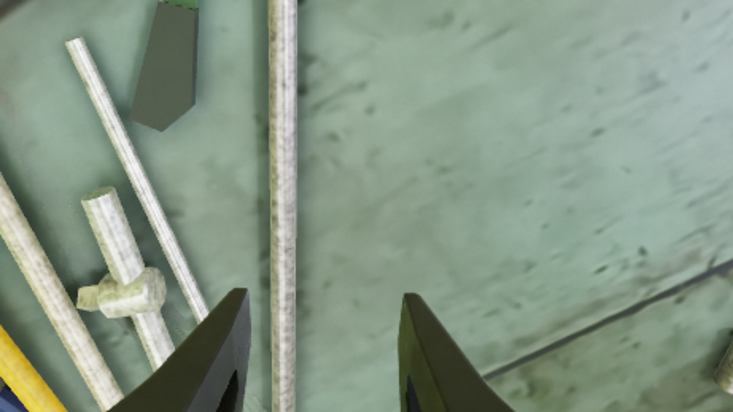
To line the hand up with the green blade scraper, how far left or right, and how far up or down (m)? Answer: left: 0.062 and up: 0.005
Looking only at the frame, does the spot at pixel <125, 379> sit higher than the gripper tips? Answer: no
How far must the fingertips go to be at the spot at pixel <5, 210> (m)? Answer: 0.169
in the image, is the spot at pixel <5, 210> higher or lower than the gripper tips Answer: higher
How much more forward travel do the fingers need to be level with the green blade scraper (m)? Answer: 0.114
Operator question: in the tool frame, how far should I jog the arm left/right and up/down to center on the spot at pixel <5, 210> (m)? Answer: left: 0.130 and down: 0.046
